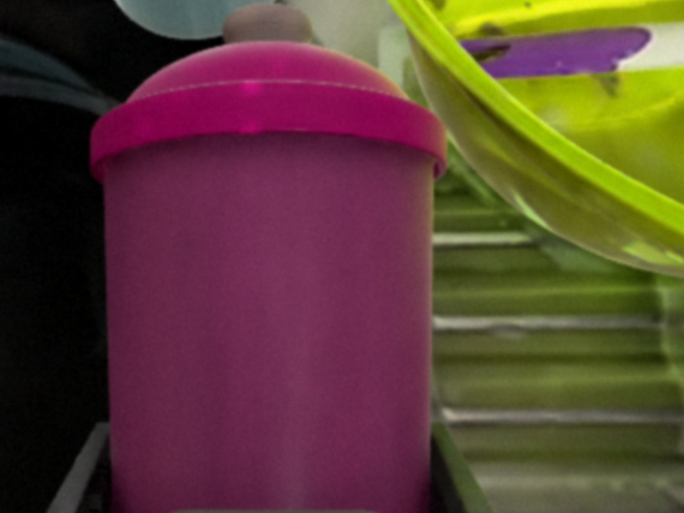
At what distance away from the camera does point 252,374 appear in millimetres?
116

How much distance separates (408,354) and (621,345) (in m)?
0.159

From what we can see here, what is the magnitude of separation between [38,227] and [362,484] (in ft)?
0.900

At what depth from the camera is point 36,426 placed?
0.292 metres

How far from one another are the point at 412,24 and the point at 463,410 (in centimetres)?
13.2

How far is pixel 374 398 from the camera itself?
12.3cm

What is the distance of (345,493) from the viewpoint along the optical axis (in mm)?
119

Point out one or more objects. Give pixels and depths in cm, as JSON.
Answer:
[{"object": "magenta lid", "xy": [187, 103], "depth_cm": 11.7}]

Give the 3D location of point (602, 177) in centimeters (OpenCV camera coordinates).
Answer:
(6.3, -1.9, 17.4)

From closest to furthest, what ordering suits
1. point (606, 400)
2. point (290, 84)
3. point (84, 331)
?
point (290, 84) < point (606, 400) < point (84, 331)

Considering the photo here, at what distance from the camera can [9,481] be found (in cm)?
27.7

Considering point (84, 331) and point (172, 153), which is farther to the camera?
point (84, 331)

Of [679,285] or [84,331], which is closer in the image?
[679,285]

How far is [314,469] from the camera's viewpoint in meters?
0.117

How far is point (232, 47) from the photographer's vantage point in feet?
0.430

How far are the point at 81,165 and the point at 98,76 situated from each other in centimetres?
5.2

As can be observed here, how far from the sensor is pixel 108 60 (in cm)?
35.3

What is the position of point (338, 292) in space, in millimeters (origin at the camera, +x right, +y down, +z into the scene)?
(-1, 6, 120)
